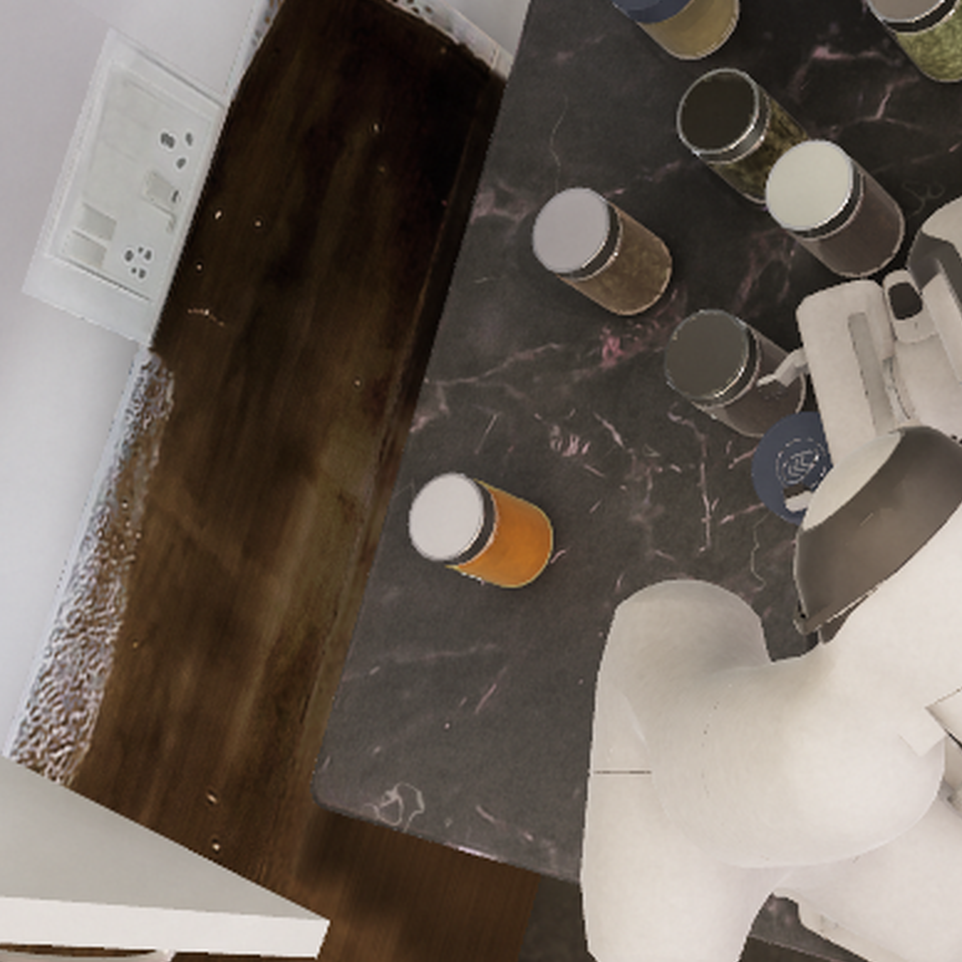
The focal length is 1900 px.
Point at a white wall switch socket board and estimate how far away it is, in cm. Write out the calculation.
Location: (140, 154)
Endpoints: (86, 319), (168, 64)
Size in pixels = sqrt((168 - 86)^2 + (319 - 64)^2) = 268 px
True size: about 24.1 cm
Distance from the camera = focal length * true size / size in pixels = 1900 * 24.1 / 268 = 170.9 cm
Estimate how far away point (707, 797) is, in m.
1.01
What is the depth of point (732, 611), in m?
1.19
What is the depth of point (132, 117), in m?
1.67
